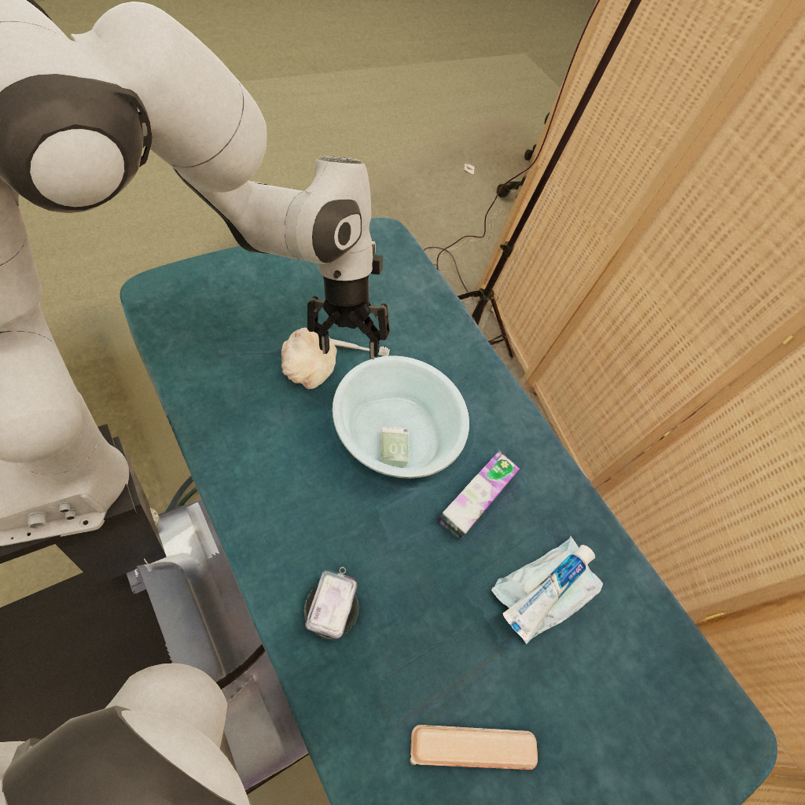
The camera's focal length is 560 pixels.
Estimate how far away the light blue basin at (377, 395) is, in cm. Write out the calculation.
Physical size ≈ 26.0 cm
Edge pixels: (334, 395), (466, 439)
Size in the image = √((466 − 334)² + (439 − 395)²) = 139 px
Depth = focal length × physical size / size in the image = 560 × 26.0 / 139 = 104.7 cm
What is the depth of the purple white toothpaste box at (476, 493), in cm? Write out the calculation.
Physical size ≈ 5.5 cm
Edge pixels: (467, 485), (489, 505)
Size in the image = √((489 − 467)² + (505 − 485)²) = 30 px
Depth = focal length × physical size / size in the image = 560 × 5.5 / 30 = 102.7 cm
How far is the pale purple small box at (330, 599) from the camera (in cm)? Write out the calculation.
Physical size ≈ 6.2 cm
Edge pixels: (315, 594), (352, 607)
Size in the image = √((352 − 315)² + (607 − 594)²) = 39 px
Depth = focal length × physical size / size in the image = 560 × 6.2 / 39 = 89.0 cm
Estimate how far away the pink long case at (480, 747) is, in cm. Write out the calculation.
Physical size ≈ 19.3 cm
Edge pixels: (412, 744), (536, 751)
Size in the image = √((536 − 412)² + (751 − 744)²) = 124 px
Depth = focal length × physical size / size in the image = 560 × 19.3 / 124 = 87.2 cm
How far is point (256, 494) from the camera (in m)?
1.00
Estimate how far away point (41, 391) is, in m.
0.60
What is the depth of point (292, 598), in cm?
92.3
